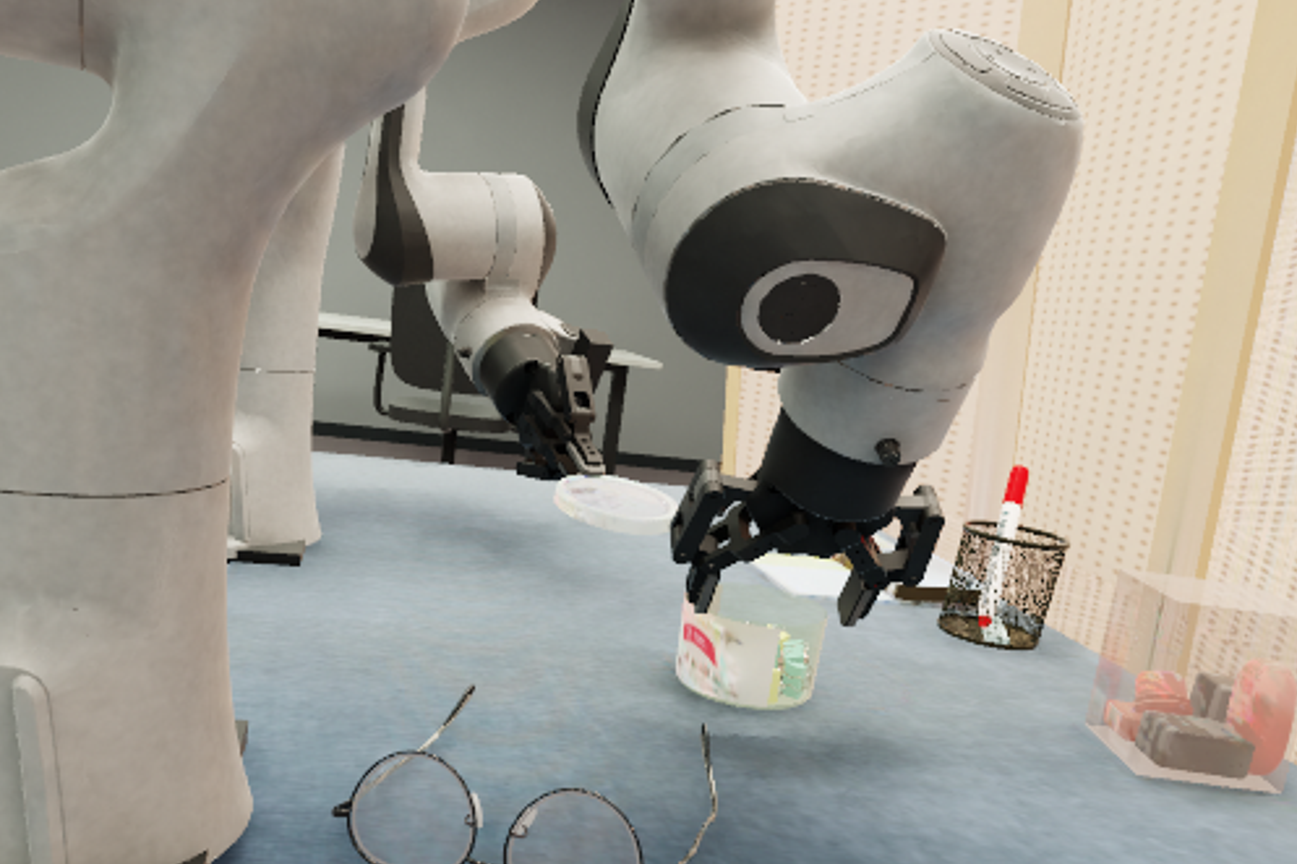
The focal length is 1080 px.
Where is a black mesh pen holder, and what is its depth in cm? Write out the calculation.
Location: (966, 627)
Edge pixels: (952, 571), (1051, 598)
Size in pixels = √((1051 − 952)² + (598 − 571)²) = 103 px
Actual size ≈ 8.0 cm
Depth = focal length × actual size / size in pixels = 1080 × 8.0 / 103 = 83.9 cm
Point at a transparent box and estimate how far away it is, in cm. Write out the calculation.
Location: (1238, 679)
Edge pixels: (1181, 780), (1226, 582)
Size in pixels = √((1226 − 1181)² + (780 − 582)²) = 203 px
Actual size ≈ 13.0 cm
Depth = focal length × actual size / size in pixels = 1080 × 13.0 / 203 = 69.2 cm
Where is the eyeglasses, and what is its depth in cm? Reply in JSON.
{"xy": [570, 828], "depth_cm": 41.5}
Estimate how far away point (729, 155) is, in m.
0.404
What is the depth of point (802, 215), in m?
0.393
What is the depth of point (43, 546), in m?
0.351
